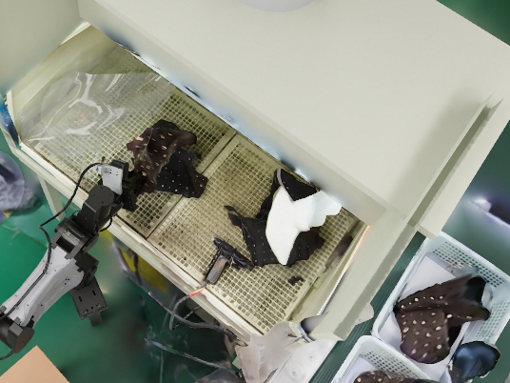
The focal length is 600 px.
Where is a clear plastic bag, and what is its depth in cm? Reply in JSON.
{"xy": [61, 111], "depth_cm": 184.3}
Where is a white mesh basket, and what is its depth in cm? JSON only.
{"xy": [380, 363], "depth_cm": 165.6}
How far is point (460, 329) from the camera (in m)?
1.712
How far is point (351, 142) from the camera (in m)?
0.989
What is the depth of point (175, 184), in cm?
176.4
